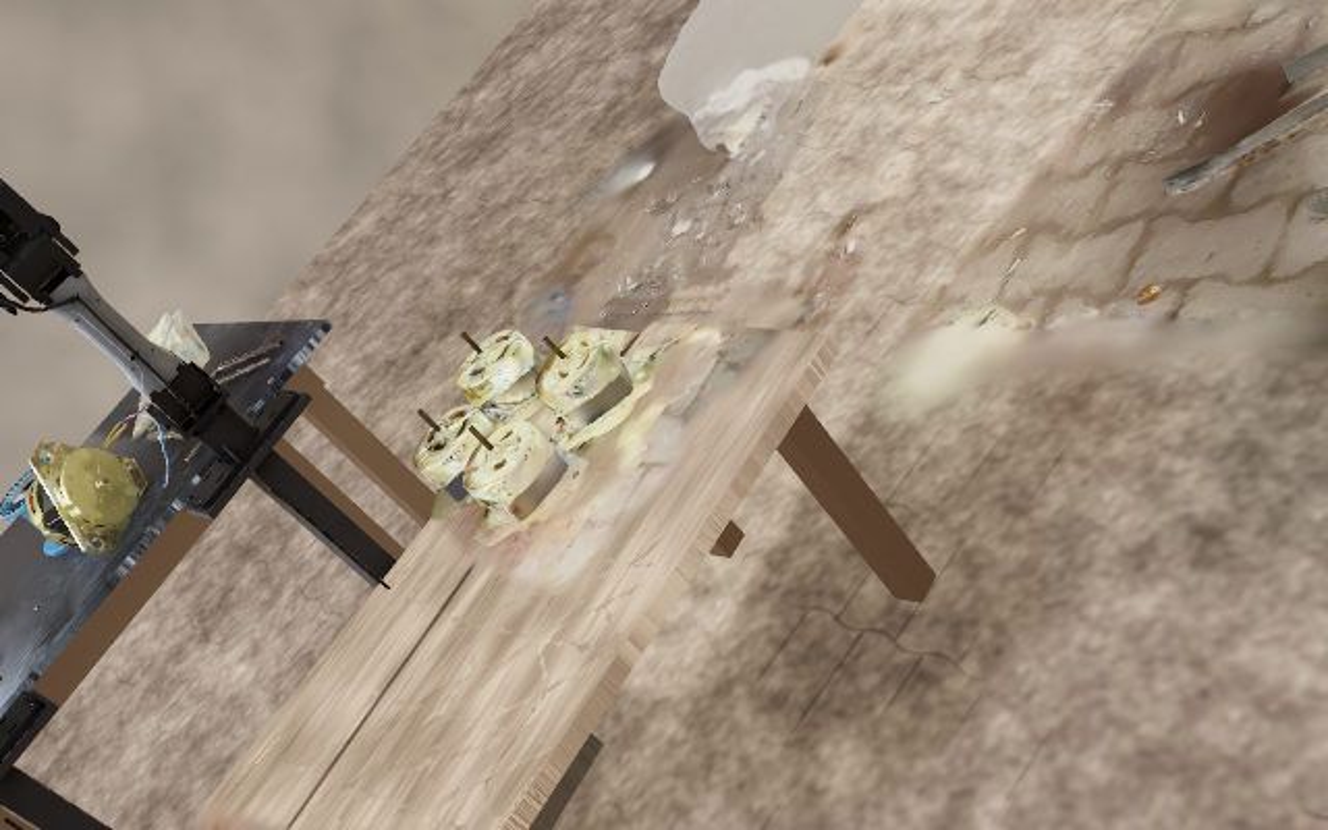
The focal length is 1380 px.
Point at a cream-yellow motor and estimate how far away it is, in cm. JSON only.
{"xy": [600, 399], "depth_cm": 182.7}
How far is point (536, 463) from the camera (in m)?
1.761
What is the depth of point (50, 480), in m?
1.896
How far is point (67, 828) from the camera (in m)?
1.723
